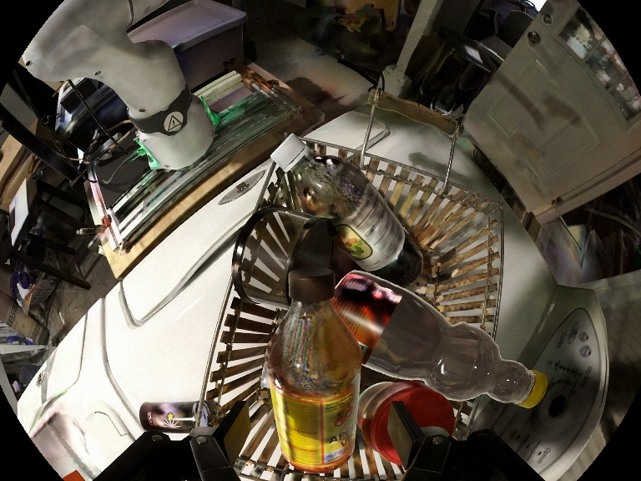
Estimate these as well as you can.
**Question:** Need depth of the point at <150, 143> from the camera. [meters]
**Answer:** Approx. 0.33 metres.

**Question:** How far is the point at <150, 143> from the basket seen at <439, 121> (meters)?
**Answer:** Approx. 0.44 metres.

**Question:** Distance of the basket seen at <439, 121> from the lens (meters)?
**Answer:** Approx. 0.21 metres.

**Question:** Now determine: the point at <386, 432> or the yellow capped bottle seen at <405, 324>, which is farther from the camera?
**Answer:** The yellow capped bottle seen at <405, 324>.

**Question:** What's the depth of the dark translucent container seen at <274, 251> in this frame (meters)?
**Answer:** Approx. 0.17 metres.

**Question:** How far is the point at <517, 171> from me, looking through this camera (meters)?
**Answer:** Approx. 1.16 metres.

